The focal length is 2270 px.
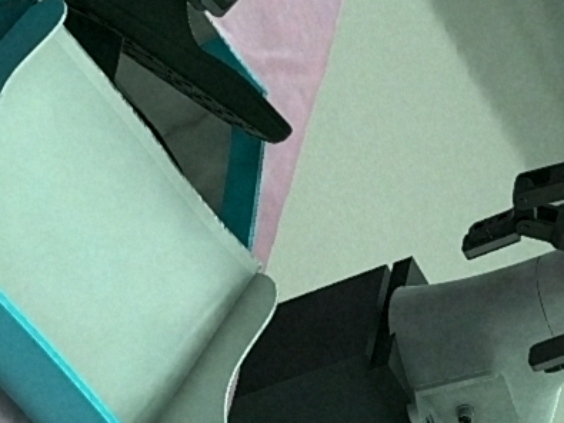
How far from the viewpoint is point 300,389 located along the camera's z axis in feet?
6.676

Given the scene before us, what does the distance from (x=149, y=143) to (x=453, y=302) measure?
574 mm

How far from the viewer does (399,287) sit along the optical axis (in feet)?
6.815

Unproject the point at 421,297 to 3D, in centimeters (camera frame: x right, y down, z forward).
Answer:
(12.6, 7.8, 204.2)

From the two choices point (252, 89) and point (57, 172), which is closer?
point (57, 172)

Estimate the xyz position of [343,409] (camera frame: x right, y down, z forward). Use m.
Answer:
(0.055, 0.177, 2.039)

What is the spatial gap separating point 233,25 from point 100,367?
55.4cm

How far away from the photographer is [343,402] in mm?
2034

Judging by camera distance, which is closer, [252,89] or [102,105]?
[102,105]

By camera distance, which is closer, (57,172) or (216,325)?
(57,172)

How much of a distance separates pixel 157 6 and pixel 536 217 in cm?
34.3

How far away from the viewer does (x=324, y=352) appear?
2.038 meters

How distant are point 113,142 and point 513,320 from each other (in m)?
0.599

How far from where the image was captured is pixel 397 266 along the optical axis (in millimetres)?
2122

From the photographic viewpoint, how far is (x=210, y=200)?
5.485 feet

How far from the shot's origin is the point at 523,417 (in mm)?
2024

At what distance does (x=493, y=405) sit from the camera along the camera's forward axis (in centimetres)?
201.4

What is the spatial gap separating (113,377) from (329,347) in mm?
552

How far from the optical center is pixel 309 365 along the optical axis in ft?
6.672

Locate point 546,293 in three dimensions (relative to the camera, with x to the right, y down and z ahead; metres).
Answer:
(0.230, 0.072, 1.977)

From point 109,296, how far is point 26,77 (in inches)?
6.28
